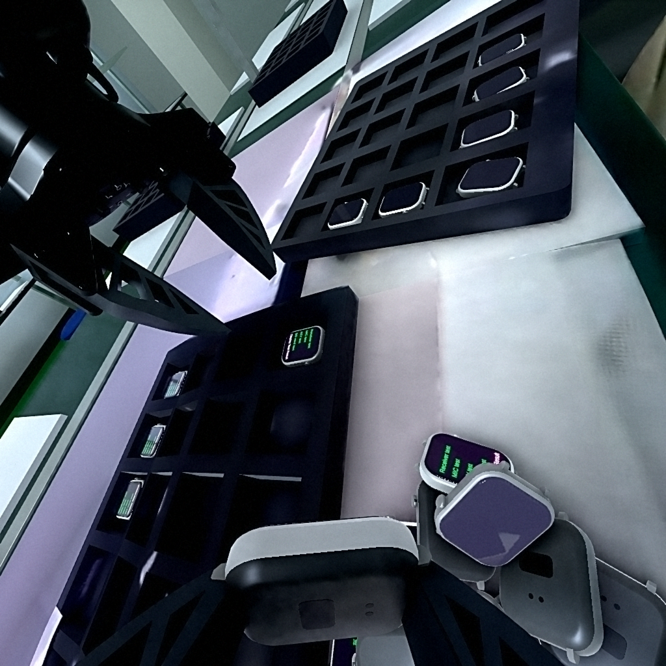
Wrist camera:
Operator: What's the range from the camera to the watch at (488, 492)? In mm, please.
Robot: It's roughly 130 mm from the lens.
Operator: quick check: the spot at pixel (654, 657) or the spot at pixel (194, 466) closer to cam?
Robot: The spot at pixel (654, 657) is the nearer one.
Operator: Depth to the spot at pixel (337, 3), please. In mm, please.
Robot: I'd estimate 1015 mm.
Operator: how far between the watch at (488, 492) and the spot at pixel (638, 162)
In mm, please.
Robot: Best guess: 283 mm.
